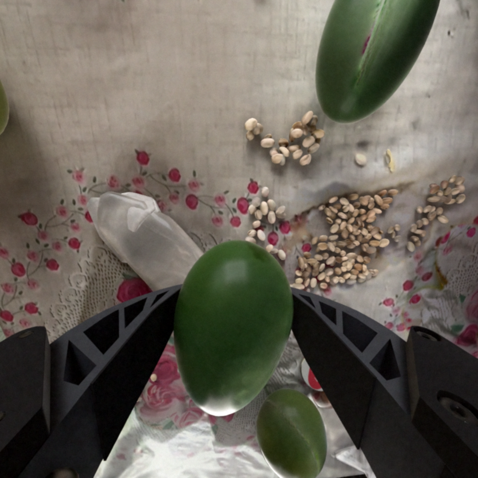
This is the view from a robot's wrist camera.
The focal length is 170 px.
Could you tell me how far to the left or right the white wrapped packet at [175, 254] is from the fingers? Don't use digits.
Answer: left forty-six millimetres
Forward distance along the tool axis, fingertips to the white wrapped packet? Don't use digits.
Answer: thirty-two millimetres
